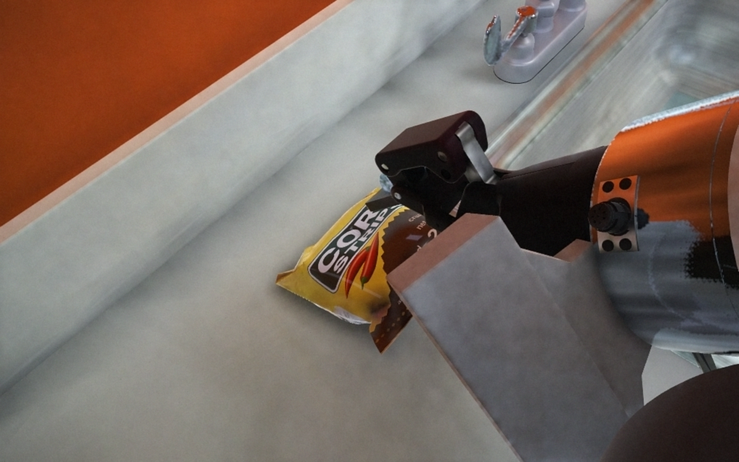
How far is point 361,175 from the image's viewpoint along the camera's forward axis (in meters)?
0.482

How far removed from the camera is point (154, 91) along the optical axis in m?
0.370

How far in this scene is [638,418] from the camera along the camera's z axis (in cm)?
9.8

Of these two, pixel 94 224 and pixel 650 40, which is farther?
pixel 650 40

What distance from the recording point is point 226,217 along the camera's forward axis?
46.3cm

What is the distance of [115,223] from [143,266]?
5.1 cm

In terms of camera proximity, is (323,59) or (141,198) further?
(323,59)

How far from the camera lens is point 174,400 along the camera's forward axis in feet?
1.217

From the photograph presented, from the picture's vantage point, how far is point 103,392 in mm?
377

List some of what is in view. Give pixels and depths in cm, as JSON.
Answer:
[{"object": "faucet handle", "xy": [491, 37], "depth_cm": 42.6}]

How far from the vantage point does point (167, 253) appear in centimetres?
43.6

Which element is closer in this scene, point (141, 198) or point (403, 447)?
point (403, 447)

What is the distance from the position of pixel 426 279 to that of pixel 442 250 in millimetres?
11

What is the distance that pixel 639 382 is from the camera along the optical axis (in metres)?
0.192

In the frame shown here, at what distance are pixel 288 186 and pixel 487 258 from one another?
1.104 feet

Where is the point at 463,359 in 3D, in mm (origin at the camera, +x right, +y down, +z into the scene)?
(28, 38, 166)

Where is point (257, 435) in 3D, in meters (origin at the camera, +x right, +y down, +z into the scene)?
(-0.071, 0.130, 0.353)

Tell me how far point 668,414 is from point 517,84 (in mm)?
494
